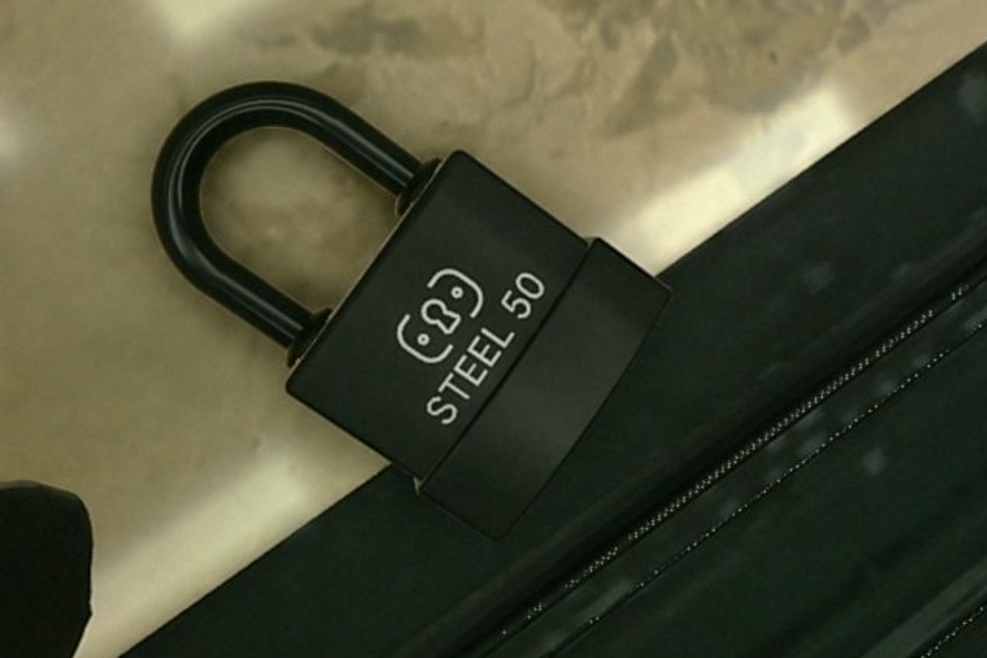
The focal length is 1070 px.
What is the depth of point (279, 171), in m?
0.202
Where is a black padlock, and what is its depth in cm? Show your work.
Position in the image: (451, 387)
Endpoints: (166, 136), (594, 422)
Size in the image = sqrt((594 - 166)^2 + (422 - 136)^2) = 515 px
Real size: about 8.9 cm
Distance = focal length * real size / size in the image = 1070 * 8.9 / 515 = 18.5 cm
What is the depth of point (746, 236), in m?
0.239
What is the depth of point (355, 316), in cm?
18.2
